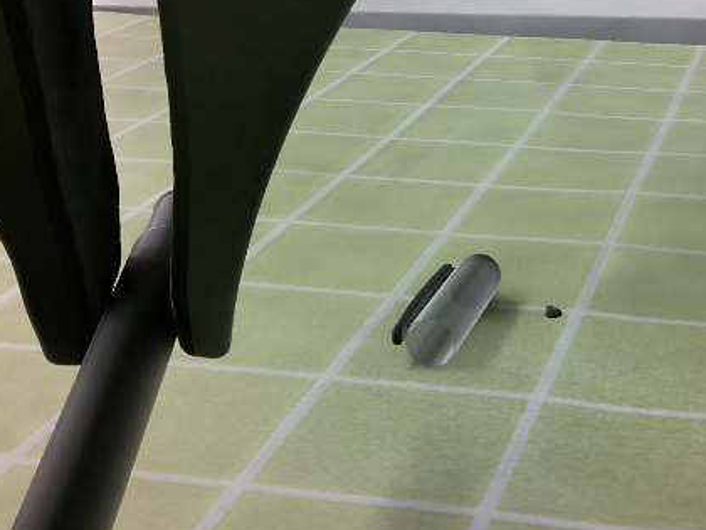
<question>Which is nearer in depth, the black pen @ (89, 492) or the clear pen cap @ (449, 303)?</question>
<answer>From the camera's viewpoint, the closer of the black pen @ (89, 492) and the clear pen cap @ (449, 303) is the black pen.</answer>
<question>What distance is there between the black pen @ (89, 492) and the clear pen cap @ (449, 303), in m?</question>
<answer>The Euclidean distance from the black pen @ (89, 492) to the clear pen cap @ (449, 303) measures 0.168 m.</answer>
<question>Need depth of the surface at (422, 46) from the camera. (Unit: m)</question>
<answer>The surface at (422, 46) lies at roughly 0.630 m from the camera.</answer>
<question>How far is the surface at (142, 226) from me, looking through this camera, in m?</question>
<answer>The camera is separated from the surface at (142, 226) by 0.390 m.</answer>
<question>What is the true 3D distance from the surface at (283, 310) to the surface at (422, 46), in m?</question>
<answer>The 3D distance between the surface at (283, 310) and the surface at (422, 46) comes to 0.315 m.</answer>
<question>Say which is nearer to the lens: the surface at (348, 374) or the surface at (466, 238).</question>
<answer>Between the surface at (348, 374) and the surface at (466, 238), the one that comes first in depth is the surface at (348, 374).</answer>
<question>Less than 0.14 m from the camera: is that where the surface at (236, 339) is? True or false?</question>
<answer>False</answer>
<question>What's the as-the-crow-flies distance from the surface at (348, 374) to the surface at (236, 339), in m?</question>
<answer>The vector from the surface at (348, 374) to the surface at (236, 339) has a length of 0.029 m.</answer>
